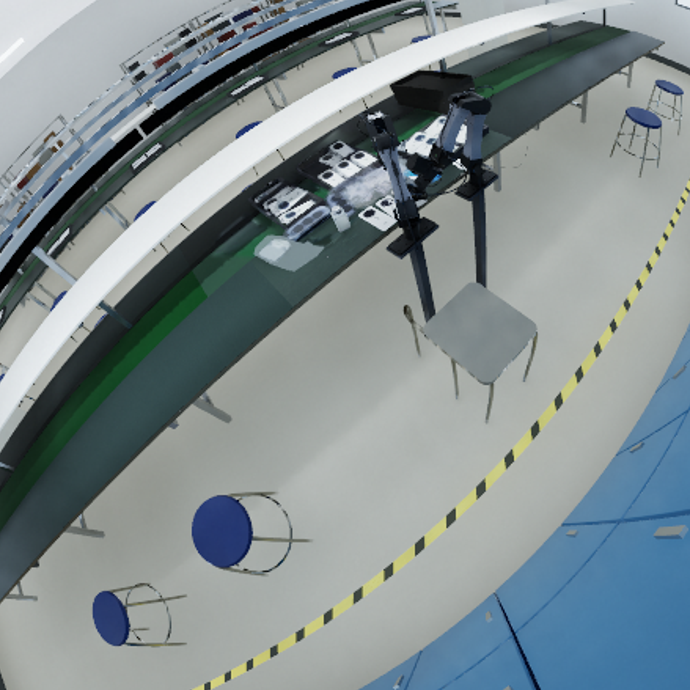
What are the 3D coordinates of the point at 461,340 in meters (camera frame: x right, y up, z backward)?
(0.445, 0.019, -1.339)

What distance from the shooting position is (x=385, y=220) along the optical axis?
54.80 inches

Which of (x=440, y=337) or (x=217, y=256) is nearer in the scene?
(x=440, y=337)

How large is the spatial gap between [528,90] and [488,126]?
66.3 centimetres

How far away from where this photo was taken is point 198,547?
1.27 meters

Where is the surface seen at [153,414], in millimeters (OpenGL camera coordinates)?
(-775, -277, -1305)

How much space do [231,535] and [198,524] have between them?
0.590ft

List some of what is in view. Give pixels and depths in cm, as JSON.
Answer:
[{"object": "dark grey tray", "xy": [307, 168], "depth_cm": 182.6}, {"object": "translucent bag", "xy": [304, 253], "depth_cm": 143.8}, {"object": "stool", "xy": [475, 345], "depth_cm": 131.1}]

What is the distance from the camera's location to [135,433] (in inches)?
50.83

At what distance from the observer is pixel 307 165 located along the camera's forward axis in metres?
1.84

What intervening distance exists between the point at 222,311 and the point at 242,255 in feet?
1.07

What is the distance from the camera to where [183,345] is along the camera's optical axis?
1428mm

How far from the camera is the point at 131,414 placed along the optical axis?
134.9cm

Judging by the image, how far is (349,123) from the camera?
2021mm

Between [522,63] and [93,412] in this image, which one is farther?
[522,63]

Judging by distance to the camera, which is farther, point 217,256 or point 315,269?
point 217,256

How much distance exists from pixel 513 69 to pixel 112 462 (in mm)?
3350

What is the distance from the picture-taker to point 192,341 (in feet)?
4.65
